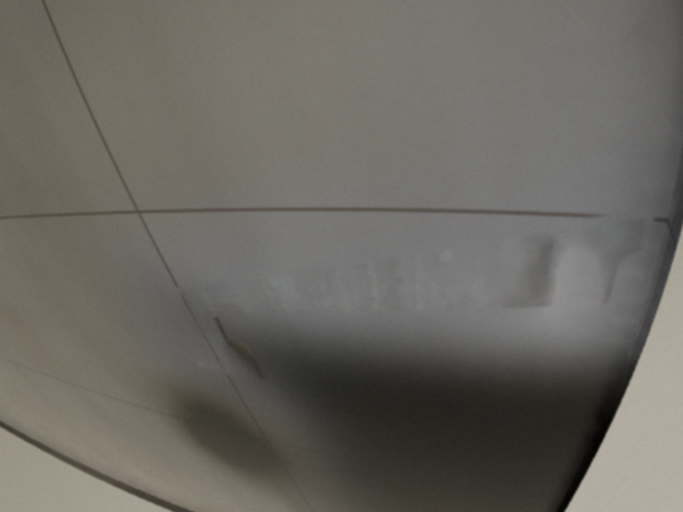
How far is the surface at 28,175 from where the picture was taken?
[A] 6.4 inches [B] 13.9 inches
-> [B] 13.9 inches
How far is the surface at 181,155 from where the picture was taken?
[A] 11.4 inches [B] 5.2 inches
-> [A] 11.4 inches
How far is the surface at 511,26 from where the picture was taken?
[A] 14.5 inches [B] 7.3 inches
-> [B] 7.3 inches
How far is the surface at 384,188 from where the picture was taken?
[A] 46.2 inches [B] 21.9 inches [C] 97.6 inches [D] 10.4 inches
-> [D] 10.4 inches
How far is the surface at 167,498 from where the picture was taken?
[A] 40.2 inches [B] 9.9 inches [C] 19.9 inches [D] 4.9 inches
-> [A] 40.2 inches
